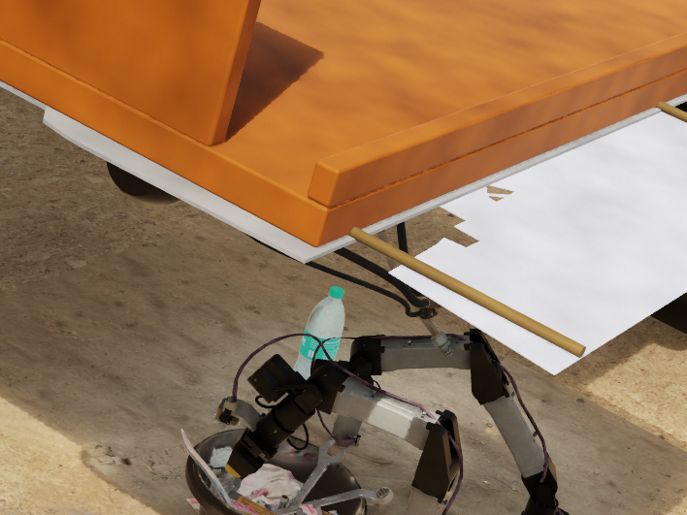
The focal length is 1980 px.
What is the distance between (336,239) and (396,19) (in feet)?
2.95

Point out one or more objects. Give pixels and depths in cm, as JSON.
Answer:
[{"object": "silver open-end wrench", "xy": [317, 472], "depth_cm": 386.8}, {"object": "silver ring wrench", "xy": [368, 494], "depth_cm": 378.9}]

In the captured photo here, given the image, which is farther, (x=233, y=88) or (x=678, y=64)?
(x=678, y=64)

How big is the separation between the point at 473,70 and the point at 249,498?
981 millimetres

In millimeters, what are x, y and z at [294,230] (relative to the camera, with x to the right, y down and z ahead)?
(-69, -38, 2785)

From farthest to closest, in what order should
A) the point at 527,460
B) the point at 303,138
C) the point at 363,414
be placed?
1. the point at 527,460
2. the point at 363,414
3. the point at 303,138

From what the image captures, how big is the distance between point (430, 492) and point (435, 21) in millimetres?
873

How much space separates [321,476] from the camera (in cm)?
391.1

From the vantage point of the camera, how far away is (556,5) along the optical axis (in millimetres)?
3977

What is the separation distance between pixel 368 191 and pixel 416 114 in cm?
38.5

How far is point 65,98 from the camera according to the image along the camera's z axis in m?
2.95

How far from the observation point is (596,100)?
3466mm

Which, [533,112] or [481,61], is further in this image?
[481,61]

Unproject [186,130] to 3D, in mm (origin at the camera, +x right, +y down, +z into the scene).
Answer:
(-226, -183, 2845)

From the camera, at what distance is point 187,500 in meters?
3.85

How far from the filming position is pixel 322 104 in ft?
10.22

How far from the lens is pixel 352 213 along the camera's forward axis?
2.82 meters

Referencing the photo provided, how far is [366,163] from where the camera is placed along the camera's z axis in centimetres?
278.7
